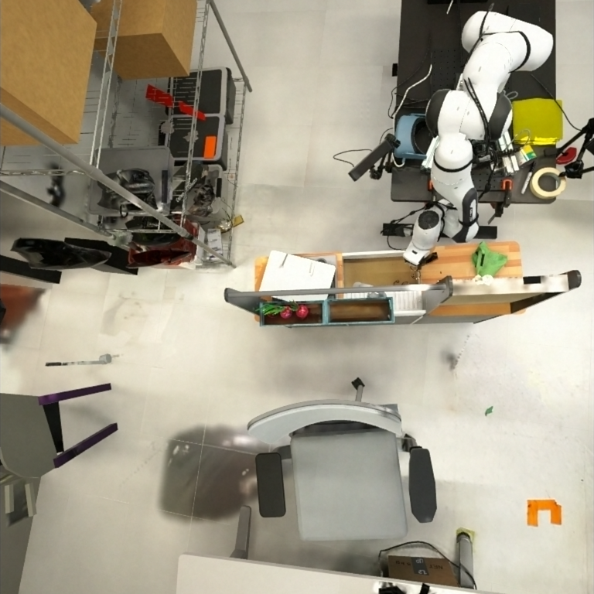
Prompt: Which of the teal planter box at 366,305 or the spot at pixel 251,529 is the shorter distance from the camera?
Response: The teal planter box at 366,305

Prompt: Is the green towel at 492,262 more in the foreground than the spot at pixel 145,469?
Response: Yes

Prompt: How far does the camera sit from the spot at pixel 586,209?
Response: Approx. 2.14 m

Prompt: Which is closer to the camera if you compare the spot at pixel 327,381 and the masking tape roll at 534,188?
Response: The masking tape roll at 534,188

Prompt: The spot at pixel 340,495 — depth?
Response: Approx. 1.69 m

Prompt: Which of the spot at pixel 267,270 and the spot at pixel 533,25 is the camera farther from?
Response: The spot at pixel 267,270

